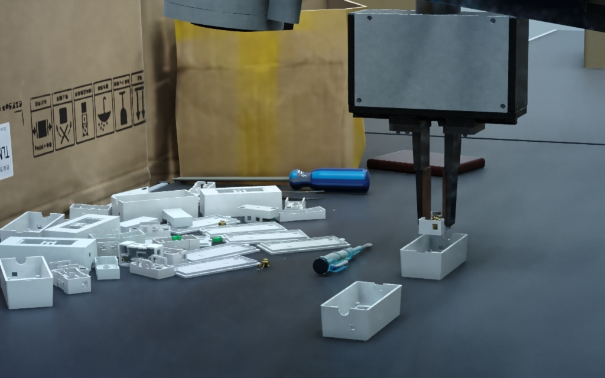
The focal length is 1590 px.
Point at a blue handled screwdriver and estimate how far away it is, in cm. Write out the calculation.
Location: (327, 184)
Edge pixels: (177, 177), (369, 180)
Apparent span = sqrt((369 - 177)^2 + (180 - 177)^2) = 192 px
True span ≈ 21.7 cm
Distance from the camera = focal length * true span / apparent span = 1590 * 21.7 / 192 = 179.7 cm
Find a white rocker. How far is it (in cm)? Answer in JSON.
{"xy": [181, 217], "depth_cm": 149.7}
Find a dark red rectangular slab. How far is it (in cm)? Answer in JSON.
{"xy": [388, 160], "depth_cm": 180.6}
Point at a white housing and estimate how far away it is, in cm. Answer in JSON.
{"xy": [358, 303], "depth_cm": 119.0}
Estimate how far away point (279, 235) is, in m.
1.47
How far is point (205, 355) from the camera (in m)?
1.10
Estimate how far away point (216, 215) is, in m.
1.55
